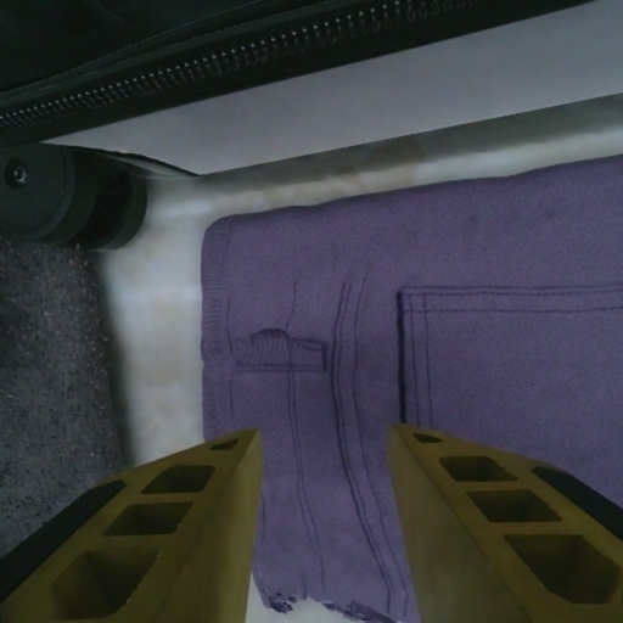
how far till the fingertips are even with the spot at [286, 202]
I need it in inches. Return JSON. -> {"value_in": 3.8}
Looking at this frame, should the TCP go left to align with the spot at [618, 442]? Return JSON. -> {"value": false}
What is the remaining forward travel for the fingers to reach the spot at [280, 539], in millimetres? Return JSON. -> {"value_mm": 44}
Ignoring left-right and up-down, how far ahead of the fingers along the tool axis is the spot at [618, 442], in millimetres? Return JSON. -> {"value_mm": 33}
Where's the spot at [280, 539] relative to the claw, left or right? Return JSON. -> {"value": "left"}
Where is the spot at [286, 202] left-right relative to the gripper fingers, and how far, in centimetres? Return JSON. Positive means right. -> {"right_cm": -1.7}
